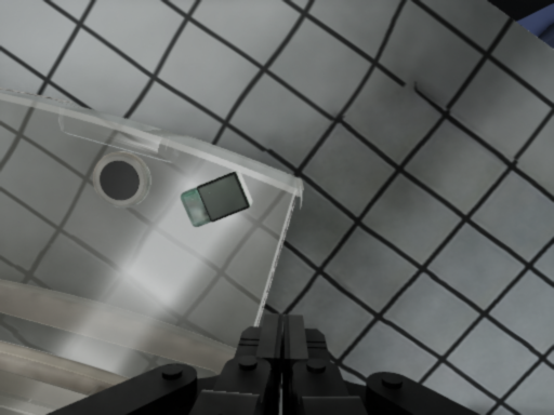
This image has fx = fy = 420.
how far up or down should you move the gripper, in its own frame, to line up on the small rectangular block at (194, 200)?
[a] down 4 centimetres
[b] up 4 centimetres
[b] up 4 centimetres
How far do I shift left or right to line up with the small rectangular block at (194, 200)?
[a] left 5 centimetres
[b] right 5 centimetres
[a] left 5 centimetres
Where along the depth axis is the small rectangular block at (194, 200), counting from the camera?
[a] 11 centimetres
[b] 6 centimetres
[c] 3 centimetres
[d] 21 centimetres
[d] 21 centimetres
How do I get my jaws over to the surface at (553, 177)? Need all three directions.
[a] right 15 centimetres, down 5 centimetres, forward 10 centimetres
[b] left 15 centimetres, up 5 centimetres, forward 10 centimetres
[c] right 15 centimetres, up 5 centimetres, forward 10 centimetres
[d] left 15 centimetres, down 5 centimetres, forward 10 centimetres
[c] right 15 centimetres, up 5 centimetres, forward 10 centimetres
